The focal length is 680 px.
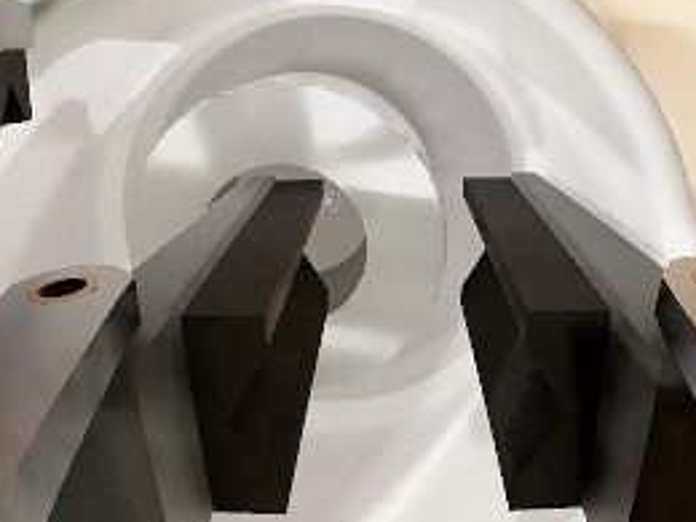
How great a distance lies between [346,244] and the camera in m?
0.139

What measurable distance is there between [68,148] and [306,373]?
0.051m

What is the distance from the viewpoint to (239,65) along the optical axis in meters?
0.129

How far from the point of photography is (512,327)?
82 millimetres

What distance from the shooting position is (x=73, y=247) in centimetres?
10.9

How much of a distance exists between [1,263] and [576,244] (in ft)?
0.250

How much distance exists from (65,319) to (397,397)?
97 mm

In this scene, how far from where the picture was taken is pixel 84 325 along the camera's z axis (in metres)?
0.042

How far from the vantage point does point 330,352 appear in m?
0.117

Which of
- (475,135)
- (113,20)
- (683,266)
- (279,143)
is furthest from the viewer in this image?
(475,135)

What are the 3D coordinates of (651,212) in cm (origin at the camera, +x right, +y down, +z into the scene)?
(3.3, -0.6, 6.9)

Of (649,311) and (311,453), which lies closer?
(649,311)

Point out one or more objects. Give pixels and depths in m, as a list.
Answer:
- white roll (413,266): 0.111 m

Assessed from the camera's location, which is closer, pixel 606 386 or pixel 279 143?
pixel 606 386

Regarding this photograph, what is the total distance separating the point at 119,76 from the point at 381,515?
81 mm

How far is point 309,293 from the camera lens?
0.103 meters

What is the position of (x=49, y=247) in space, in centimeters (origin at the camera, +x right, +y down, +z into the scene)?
(-4.7, -0.3, 10.2)

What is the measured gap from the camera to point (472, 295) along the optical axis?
10.4cm
